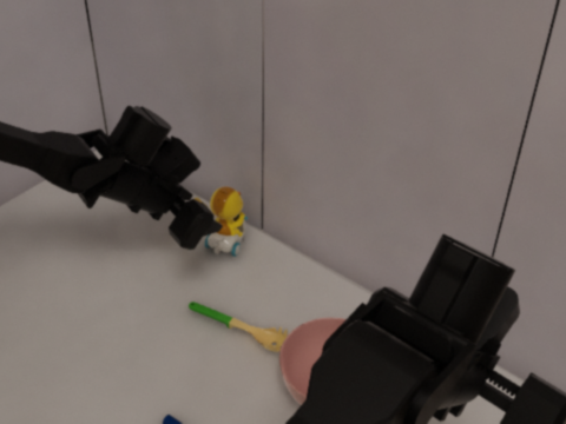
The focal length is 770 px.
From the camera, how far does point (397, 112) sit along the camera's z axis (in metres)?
1.013

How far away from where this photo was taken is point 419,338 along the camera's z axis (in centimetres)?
52.6

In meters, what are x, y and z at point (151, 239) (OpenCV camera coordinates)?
(-0.227, 0.048, 1.324)

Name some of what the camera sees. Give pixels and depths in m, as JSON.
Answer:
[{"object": "yellow duck toy", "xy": [222, 205], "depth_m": 1.231}, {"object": "pasta fork", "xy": [263, 333], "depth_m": 1.157}]

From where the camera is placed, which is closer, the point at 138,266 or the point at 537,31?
the point at 537,31

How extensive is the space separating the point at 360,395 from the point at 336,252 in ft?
2.542

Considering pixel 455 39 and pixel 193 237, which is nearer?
pixel 455 39

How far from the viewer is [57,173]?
94.9 cm

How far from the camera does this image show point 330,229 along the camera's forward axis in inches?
48.27

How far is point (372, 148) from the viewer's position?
107.8 cm

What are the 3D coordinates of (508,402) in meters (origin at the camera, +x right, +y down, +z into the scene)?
(0.181, 0.152, 0.621)

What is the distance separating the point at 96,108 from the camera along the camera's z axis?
147.5 centimetres

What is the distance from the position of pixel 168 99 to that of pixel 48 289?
1.245 feet

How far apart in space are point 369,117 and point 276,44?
17.4 centimetres

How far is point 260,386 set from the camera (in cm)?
109.1

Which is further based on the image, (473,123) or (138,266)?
(138,266)

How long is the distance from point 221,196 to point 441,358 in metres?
0.755

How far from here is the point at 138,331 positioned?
1166 millimetres
